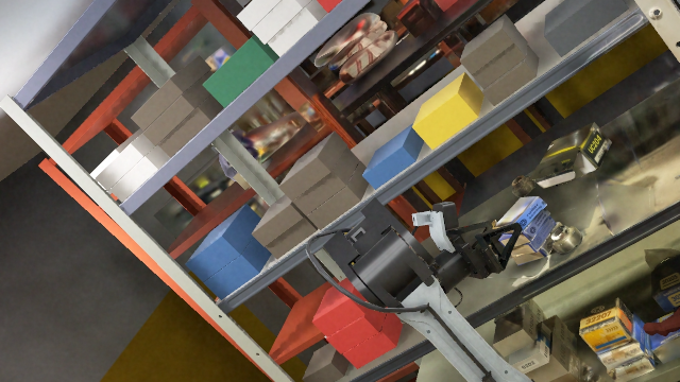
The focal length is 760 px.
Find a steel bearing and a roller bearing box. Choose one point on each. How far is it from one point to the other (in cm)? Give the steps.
Steel bearing: pixel (565, 239), depth ≈ 120.0 cm
Roller bearing box: pixel (541, 237), depth ≈ 124.7 cm
Gap across the image ≈ 2.6 cm
Depth gap = 124.7 − 120.0 = 4.7 cm
Distance = √(gap across the image² + depth gap²) = √(2.6² + 4.7²) = 5.4 cm
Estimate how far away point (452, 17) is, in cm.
207.8
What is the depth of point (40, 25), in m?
2.358
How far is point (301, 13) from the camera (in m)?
1.130
